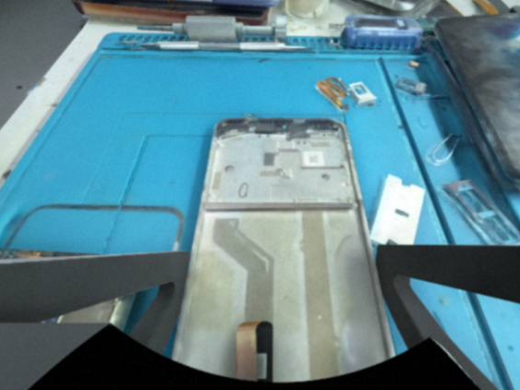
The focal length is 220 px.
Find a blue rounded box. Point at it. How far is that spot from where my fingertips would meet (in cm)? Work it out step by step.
Where the fingertips would meet: at (282, 264), depth ≈ 9.2 cm
Blue rounded box: at (395, 32), depth ≈ 16.9 cm
Forward = object depth - fingertip depth = 16.9 - 9.2 = 7.7 cm
Right of the fingertips ≈ 8.6 cm
Down from the fingertips ≈ -15.4 cm
Total distance = sqrt(forward^2 + right^2 + down^2) = sqrt(7.7^2 + 8.6^2 + (-15.4)^2) = 19.2 cm
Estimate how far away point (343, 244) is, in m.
0.098
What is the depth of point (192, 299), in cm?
8.7
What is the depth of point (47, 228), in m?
0.106
